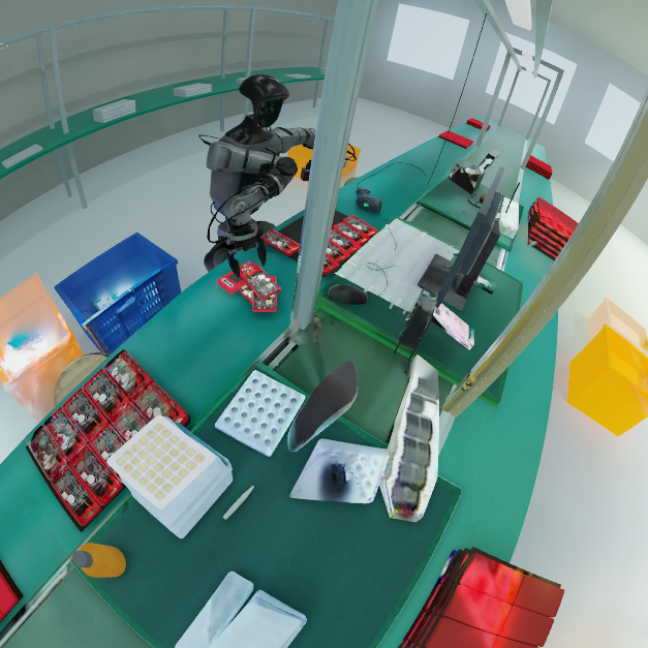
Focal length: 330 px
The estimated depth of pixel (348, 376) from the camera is 0.513 meters.
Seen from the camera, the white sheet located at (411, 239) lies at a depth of 1.156 meters.
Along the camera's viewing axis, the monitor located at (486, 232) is 0.718 meters out.
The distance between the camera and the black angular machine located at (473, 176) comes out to 1.517 meters.
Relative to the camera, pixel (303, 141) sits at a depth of 1.047 meters.
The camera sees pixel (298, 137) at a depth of 1.008 meters.
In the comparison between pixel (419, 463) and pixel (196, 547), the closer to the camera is pixel (196, 547).
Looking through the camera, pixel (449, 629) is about 0.354 meters away.
